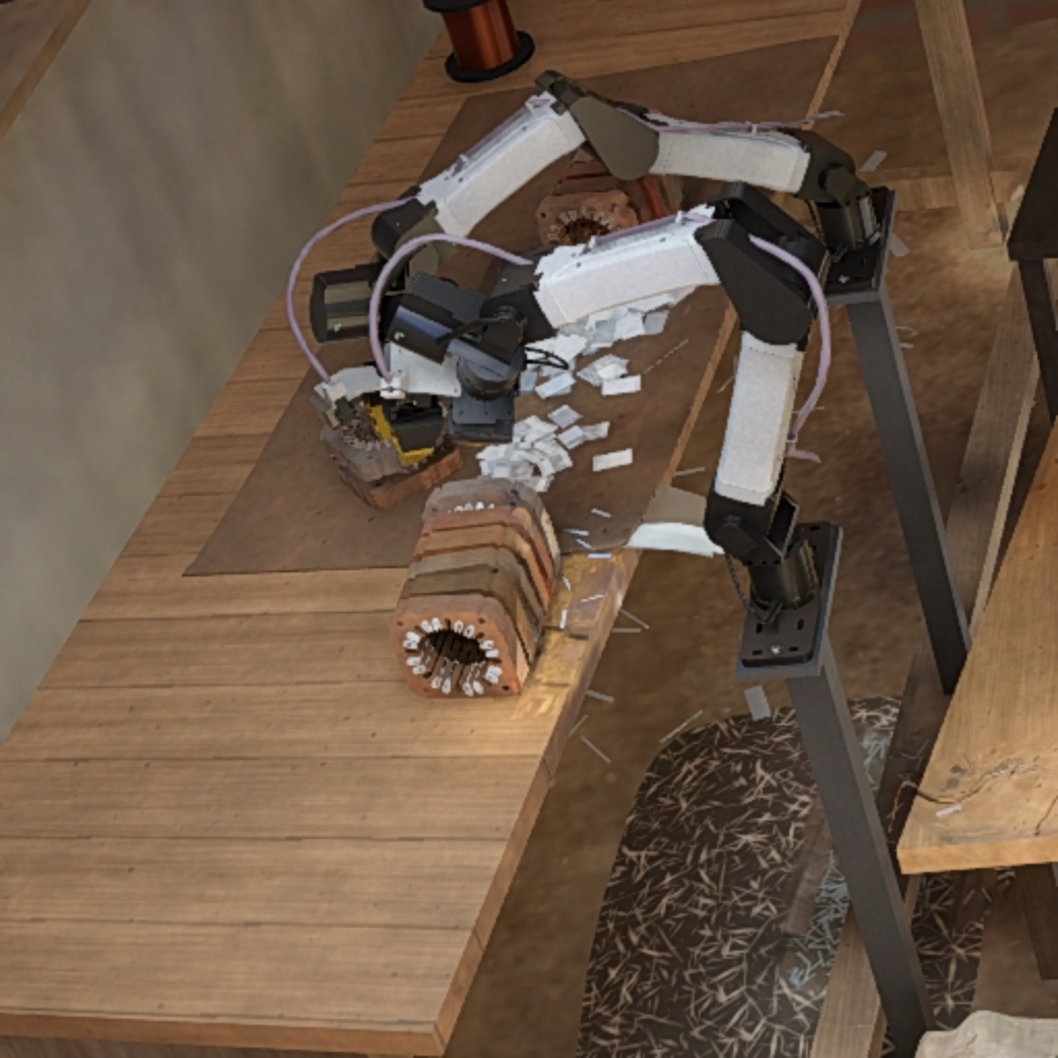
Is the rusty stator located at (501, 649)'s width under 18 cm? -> Yes
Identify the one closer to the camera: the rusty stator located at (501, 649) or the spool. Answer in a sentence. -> Between the rusty stator located at (501, 649) and the spool, the lens is nearest to the rusty stator.
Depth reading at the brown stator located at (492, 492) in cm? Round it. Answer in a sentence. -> From the lens, the brown stator located at (492, 492) is about 269 cm away.
